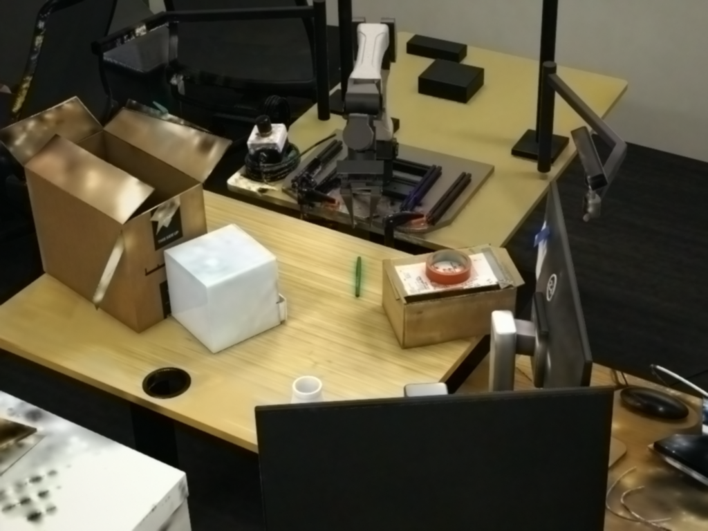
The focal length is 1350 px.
How long would a straight line from the computer monitor near [556, 324] to the spot at pixel [182, 361] be?

around 2.7 feet

Estimate depth: the large brown cardboard box near [119, 231].

around 8.5 feet

Estimate, in the real 3D scene, the distance from the large brown cardboard box near [119, 231] to the computer mouse near [676, 407].

around 3.7 feet

The spot at pixel [251, 332] to the spot at pixel [520, 377], how far?

around 1.8 feet

